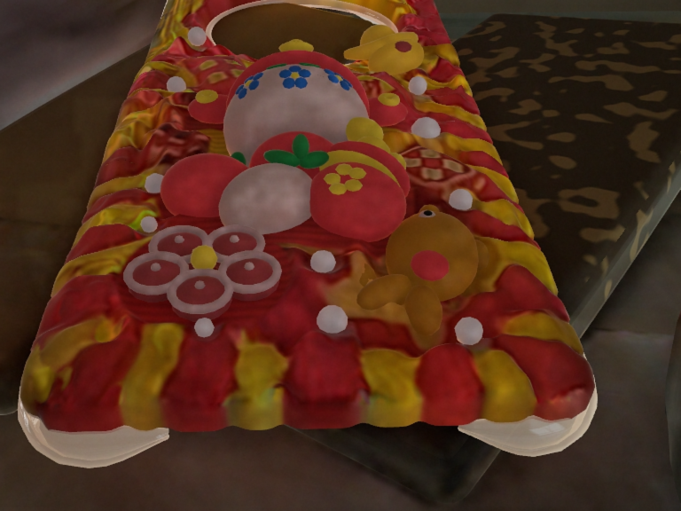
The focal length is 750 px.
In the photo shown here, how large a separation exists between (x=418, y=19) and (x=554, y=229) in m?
0.086

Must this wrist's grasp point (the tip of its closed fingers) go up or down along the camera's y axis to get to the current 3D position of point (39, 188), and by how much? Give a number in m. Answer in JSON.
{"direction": "up", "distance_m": 0.024}

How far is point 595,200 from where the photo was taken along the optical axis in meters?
0.133

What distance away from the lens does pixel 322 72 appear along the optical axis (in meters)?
0.123

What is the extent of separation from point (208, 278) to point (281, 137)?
3.0 cm

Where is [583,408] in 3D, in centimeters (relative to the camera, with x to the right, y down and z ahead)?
(3.1, 2.0, 9.6)

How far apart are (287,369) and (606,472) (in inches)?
1.79

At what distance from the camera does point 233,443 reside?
0.113m

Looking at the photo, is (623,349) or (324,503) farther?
(623,349)

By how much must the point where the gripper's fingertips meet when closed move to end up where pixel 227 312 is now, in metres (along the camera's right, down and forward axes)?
(-0.012, -0.005, 0.007)

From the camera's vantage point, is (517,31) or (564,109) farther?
(517,31)

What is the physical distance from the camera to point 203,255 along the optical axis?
0.330 ft

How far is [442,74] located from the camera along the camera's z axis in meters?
0.170

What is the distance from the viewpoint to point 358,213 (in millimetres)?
109

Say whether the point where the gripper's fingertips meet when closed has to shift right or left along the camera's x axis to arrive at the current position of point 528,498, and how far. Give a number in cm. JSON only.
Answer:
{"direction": "right", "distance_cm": 2.8}

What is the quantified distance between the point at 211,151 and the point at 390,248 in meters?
0.040

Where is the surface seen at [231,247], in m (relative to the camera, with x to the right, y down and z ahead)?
(-0.015, -0.001, 0.105)

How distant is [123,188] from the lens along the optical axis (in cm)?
12.4

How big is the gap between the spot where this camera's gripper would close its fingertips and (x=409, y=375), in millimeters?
12

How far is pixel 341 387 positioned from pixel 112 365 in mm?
28

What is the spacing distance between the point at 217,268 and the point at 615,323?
0.068 m

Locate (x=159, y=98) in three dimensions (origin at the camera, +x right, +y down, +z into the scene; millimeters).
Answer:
(-35, -31, 145)

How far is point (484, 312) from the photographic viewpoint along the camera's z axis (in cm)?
10.3

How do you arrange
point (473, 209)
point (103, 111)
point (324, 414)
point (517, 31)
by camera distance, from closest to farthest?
point (324, 414)
point (473, 209)
point (103, 111)
point (517, 31)

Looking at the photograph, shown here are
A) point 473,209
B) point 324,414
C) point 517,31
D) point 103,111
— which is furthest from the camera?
point 517,31

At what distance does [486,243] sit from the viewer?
0.113 metres

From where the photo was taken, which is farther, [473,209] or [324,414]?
[473,209]
